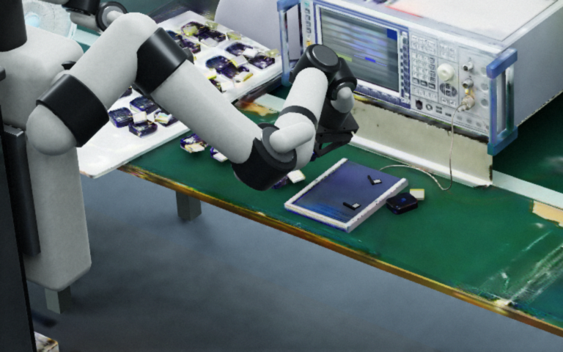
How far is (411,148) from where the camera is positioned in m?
3.72

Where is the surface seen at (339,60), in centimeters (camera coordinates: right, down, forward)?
(9.3, -18.7, 339.6)

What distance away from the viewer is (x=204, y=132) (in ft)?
10.22

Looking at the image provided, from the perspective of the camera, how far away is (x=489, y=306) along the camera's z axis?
3.35 meters

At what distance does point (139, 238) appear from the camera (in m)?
4.90

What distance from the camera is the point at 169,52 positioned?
3085 millimetres

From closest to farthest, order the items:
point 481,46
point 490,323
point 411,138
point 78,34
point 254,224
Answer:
point 481,46, point 411,138, point 78,34, point 490,323, point 254,224

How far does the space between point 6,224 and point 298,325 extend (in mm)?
1491

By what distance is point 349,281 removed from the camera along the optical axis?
15.440 feet

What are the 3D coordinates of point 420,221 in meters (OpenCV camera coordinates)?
(0.236, 0.077, 3.558)

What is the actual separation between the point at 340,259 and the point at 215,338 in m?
0.40

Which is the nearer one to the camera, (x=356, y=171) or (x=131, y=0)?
(x=356, y=171)

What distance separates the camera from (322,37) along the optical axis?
3707 mm

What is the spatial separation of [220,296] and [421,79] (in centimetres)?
122.8

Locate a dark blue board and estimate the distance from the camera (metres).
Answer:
[320, 196], 3.623 metres

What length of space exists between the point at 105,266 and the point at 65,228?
5.165 feet

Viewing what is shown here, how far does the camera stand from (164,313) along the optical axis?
15.232ft

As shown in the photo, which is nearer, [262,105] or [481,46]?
[481,46]
